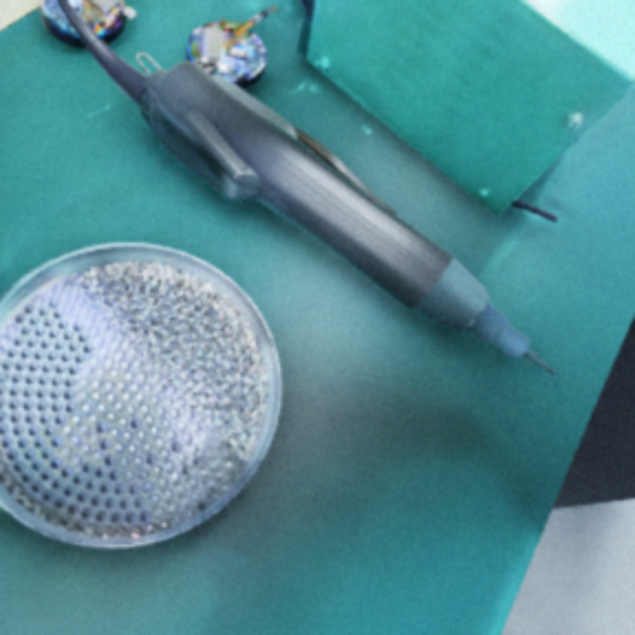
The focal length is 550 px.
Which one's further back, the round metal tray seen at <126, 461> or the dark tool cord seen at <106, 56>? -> The dark tool cord is further away.
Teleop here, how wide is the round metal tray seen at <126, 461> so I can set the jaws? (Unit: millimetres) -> About 123 mm across.
